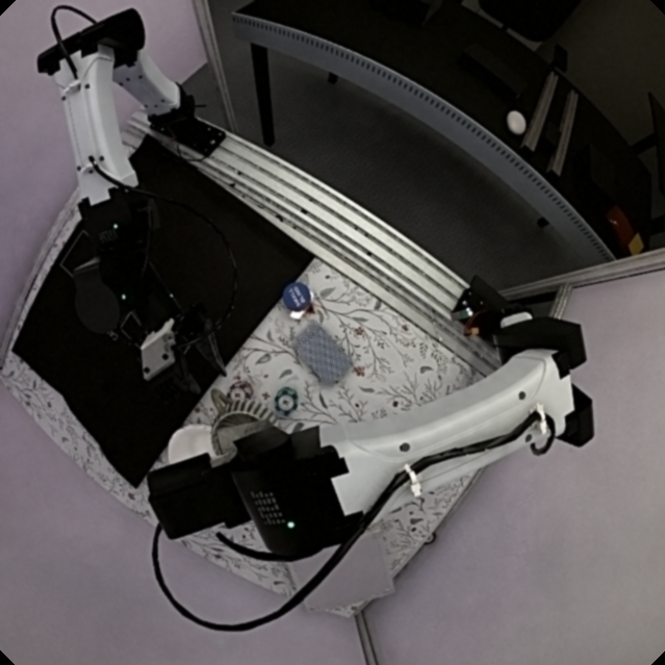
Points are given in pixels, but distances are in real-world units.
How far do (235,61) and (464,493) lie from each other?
231.5 centimetres

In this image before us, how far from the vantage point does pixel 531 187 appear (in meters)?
0.685

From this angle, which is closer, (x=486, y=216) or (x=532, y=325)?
(x=532, y=325)

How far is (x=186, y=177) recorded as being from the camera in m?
0.565

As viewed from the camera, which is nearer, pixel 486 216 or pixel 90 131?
pixel 90 131

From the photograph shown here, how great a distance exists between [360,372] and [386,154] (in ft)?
4.251

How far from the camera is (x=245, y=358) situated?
0.575 metres

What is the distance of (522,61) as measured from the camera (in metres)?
0.665

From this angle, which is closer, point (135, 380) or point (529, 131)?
point (135, 380)

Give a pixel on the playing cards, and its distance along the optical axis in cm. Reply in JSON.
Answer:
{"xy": [316, 351], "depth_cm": 57.7}

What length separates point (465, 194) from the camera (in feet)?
4.779

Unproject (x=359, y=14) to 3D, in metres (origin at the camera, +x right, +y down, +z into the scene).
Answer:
(0.081, -0.956, 0.605)

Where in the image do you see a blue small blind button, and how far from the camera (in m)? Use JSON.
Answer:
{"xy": [296, 292], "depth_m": 0.555}

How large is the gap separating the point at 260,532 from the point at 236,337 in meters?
0.434

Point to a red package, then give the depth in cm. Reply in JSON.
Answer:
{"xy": [628, 244], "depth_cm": 63.1}

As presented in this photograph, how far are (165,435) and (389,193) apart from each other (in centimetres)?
137.1

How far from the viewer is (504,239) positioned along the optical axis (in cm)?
147.1

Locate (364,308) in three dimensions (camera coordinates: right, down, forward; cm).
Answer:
(6.2, -4.6, 60.1)

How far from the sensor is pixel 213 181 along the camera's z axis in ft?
1.847

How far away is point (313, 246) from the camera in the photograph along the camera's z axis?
59.7cm
